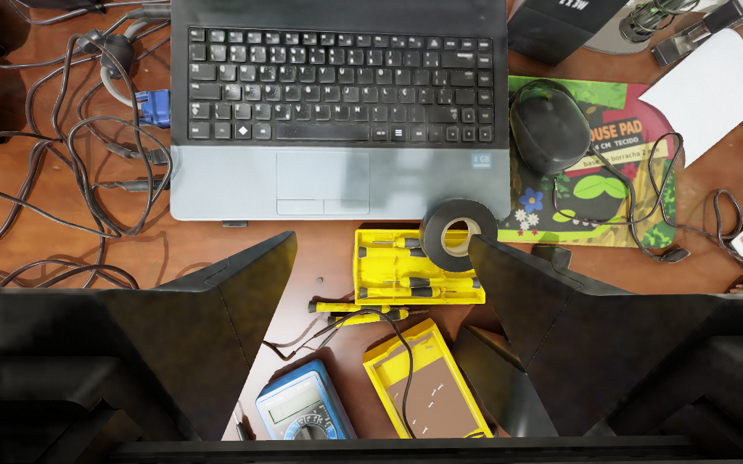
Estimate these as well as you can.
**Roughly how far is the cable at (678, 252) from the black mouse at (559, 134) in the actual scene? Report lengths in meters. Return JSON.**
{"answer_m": 0.203}

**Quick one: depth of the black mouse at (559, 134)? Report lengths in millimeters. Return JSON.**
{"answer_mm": 225}

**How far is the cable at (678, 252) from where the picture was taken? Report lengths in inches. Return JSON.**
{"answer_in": 10.0}

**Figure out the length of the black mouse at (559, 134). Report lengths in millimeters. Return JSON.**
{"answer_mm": 98}

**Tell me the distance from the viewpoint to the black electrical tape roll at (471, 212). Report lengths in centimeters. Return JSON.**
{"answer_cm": 20.6}

